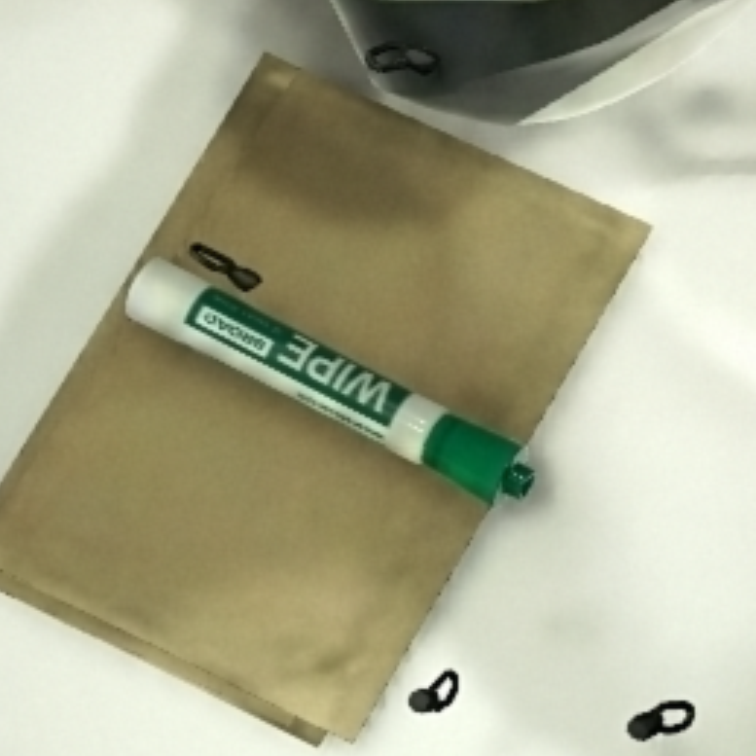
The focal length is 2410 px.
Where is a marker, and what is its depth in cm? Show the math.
Position in the image: (357, 404)
Edges: (134, 282), (428, 433)
Apparent size = √((428 - 134)² + (433 - 282)²) = 331 px
True size ≈ 9.1 cm
Distance = focal length × true size / apparent size = 2410 × 9.1 / 331 = 66.3 cm
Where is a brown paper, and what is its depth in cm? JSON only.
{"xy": [237, 121], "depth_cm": 68.7}
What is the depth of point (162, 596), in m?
0.630
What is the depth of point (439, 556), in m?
0.631
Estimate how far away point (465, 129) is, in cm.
68.5
